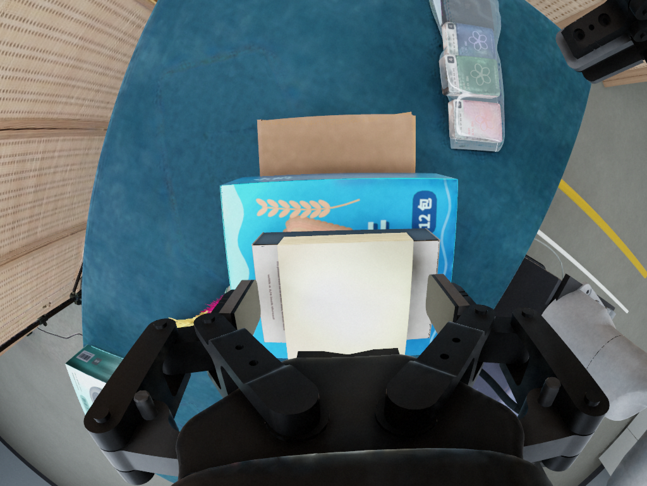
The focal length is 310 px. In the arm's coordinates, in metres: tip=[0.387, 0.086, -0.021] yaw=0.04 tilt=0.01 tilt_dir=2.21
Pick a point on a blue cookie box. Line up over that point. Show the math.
Blue cookie box: pixel (297, 200)
Spot straight below the gripper: (342, 287)
Offset right in the picture ~ -0.026 m
Offset up in the picture ~ 0.039 m
Picture right, in the arm's axes = (cos(yaw), sin(yaw)) = (cos(0.04), sin(0.04)) = (0.999, 0.040)
Picture up, in the arm's axes = (-sin(yaw), cos(yaw)) = (-0.040, 0.999)
Move = offset right * picture right + offset up * picture up = -0.026 * (0.999, 0.040) + 0.039 * (-0.040, 0.999) = (-0.028, 0.038) m
Target = tip + move = (0.387, 0.086) + (-0.028, 0.038) = (0.359, 0.124) m
Distance to move = sqrt((-0.028)**2 + 0.038**2) = 0.047 m
Lined up before moving (within 0.02 m)? 0.047 >= 0.02, so no
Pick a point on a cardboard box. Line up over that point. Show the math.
Cardboard box: pixel (383, 135)
Spot straight below the gripper: (342, 287)
Offset right in the picture ~ 0.038 m
Offset up in the picture ~ 0.084 m
Picture right, in the arm's axes = (cos(yaw), sin(yaw)) = (cos(0.04), sin(0.04)) = (0.999, 0.040)
Picture up, in the arm's axes = (-sin(yaw), cos(yaw)) = (-0.040, 0.999)
Move = offset right * picture right + offset up * picture up = 0.038 * (0.999, 0.040) + 0.084 * (-0.040, 0.999) = (0.035, 0.085) m
Target = tip + move = (0.387, 0.086) + (0.035, 0.085) = (0.422, 0.171) m
Distance to move = sqrt(0.035**2 + 0.085**2) = 0.092 m
Lined up before moving (within 0.02 m)? 0.092 >= 0.02, so no
